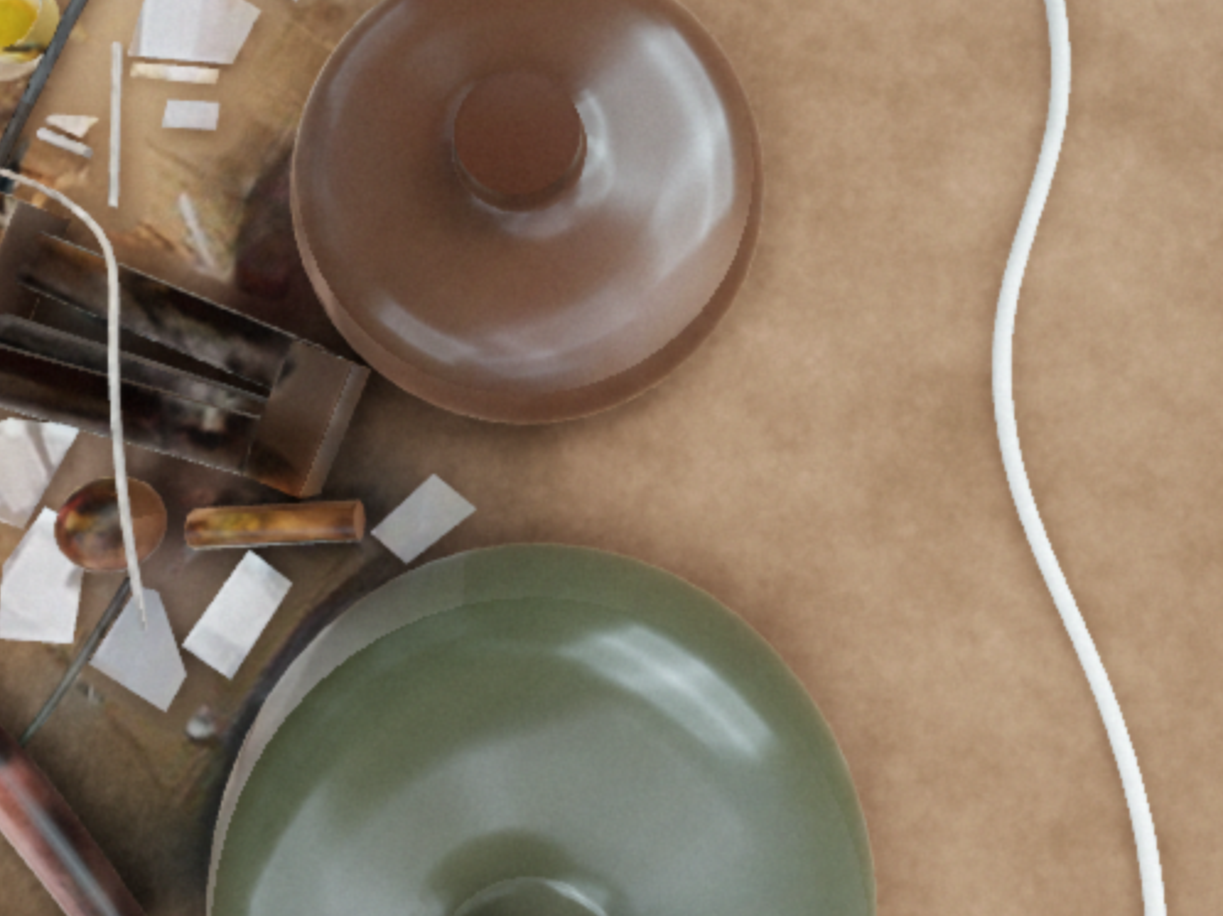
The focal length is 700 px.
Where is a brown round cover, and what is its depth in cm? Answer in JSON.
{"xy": [494, 224], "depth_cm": 17.9}
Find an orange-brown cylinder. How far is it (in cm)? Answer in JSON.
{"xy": [256, 521], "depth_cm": 20.3}
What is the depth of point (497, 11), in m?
0.18
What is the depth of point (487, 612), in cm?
17.4
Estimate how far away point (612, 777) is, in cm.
16.1
